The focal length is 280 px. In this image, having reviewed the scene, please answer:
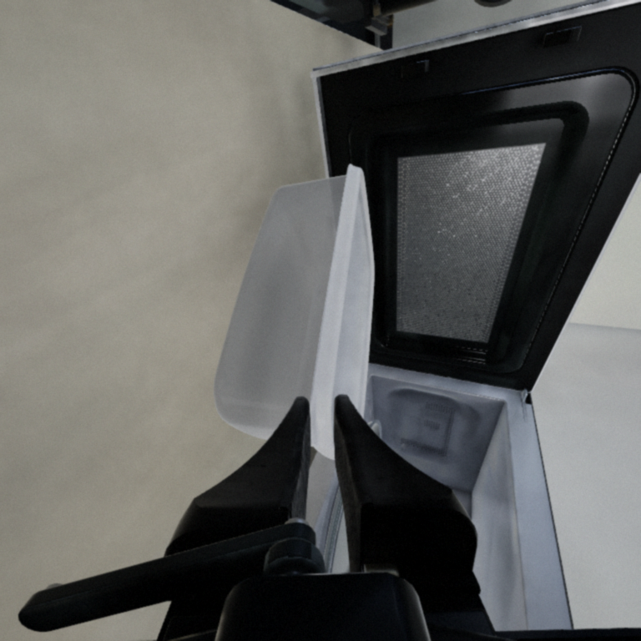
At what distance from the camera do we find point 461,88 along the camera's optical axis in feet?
0.669

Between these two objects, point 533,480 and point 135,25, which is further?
point 533,480

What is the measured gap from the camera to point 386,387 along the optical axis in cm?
43.5

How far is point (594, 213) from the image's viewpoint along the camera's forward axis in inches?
8.69

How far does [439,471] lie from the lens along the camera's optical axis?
50.9cm

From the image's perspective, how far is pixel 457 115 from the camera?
215 mm

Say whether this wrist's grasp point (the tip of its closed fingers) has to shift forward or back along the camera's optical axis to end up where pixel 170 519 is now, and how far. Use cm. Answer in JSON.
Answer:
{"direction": "forward", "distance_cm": 5.7}

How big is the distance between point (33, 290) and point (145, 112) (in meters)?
0.097

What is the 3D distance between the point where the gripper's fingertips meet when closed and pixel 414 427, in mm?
419

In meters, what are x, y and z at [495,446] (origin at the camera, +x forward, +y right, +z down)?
(0.381, 0.235, 0.170)

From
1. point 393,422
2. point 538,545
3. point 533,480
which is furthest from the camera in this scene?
point 393,422

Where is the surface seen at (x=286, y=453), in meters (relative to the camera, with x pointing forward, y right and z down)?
(0.080, -0.010, 0.038)

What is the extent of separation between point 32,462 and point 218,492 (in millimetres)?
108

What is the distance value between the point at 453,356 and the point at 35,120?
1.317 feet

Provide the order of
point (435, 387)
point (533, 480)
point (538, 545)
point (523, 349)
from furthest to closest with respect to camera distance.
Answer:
point (435, 387) → point (523, 349) → point (533, 480) → point (538, 545)

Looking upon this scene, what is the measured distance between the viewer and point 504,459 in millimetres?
328

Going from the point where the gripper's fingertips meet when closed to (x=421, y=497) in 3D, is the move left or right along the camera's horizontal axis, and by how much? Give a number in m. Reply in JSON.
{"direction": "right", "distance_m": 0.020}

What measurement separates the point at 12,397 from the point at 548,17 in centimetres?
33.6

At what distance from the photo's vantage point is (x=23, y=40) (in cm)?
9.7

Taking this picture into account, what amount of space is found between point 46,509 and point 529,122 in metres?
0.367

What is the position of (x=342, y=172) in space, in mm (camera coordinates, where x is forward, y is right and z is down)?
(272, 21, -142)

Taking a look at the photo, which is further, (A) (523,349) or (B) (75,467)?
(A) (523,349)

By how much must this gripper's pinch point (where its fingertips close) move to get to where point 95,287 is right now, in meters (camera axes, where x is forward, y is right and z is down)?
(0.002, -0.101, -0.056)

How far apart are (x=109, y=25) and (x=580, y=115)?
0.907ft

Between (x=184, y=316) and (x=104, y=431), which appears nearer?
(x=104, y=431)

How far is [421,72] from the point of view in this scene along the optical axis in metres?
0.189

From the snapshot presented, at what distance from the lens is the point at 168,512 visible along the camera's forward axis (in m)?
0.179
